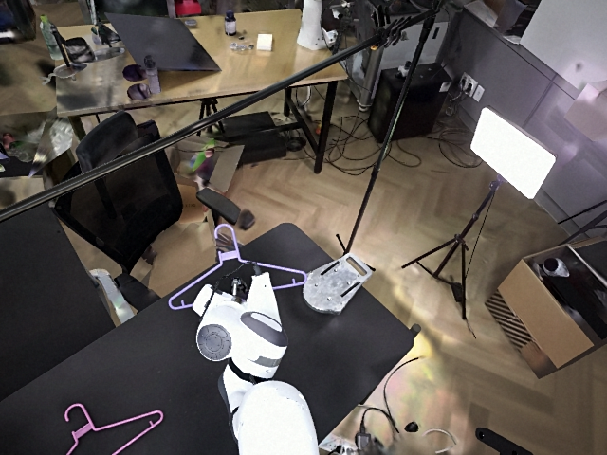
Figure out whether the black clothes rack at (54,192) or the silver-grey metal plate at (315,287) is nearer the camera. the black clothes rack
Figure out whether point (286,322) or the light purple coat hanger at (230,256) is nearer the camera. the light purple coat hanger at (230,256)
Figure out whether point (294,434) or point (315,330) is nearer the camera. point (294,434)
